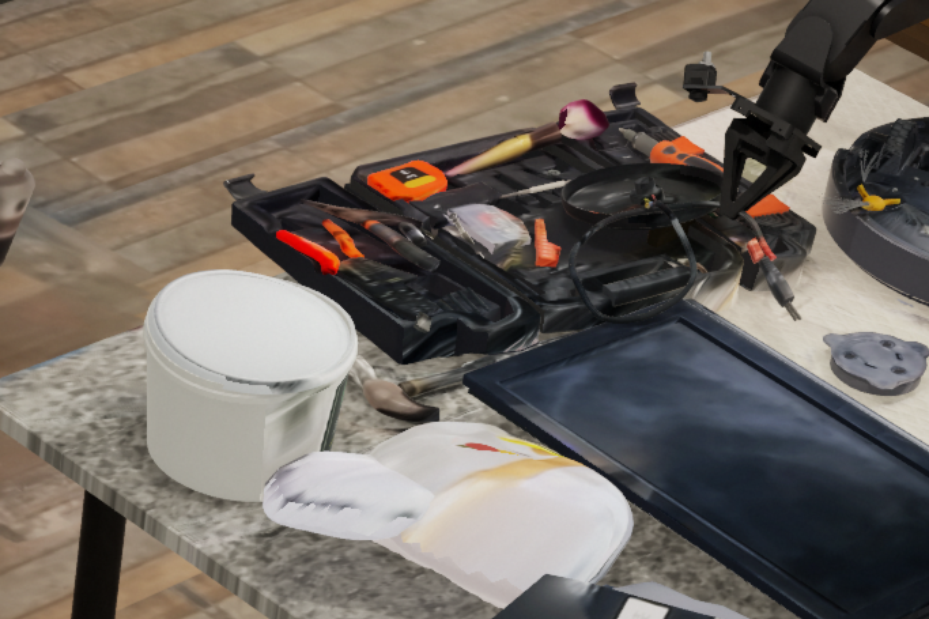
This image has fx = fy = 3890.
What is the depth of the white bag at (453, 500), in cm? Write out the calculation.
True size ~ 25.9 cm
Edges: (325, 451), (614, 561)
Size in the image = sqrt((614 - 325)**2 + (561 - 451)**2) = 309 px
Distance = focal length * true size / size in the image = 3890 * 25.9 / 309 = 326.1 cm
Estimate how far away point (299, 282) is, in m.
3.622
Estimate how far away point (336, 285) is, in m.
3.576
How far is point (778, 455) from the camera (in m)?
3.385
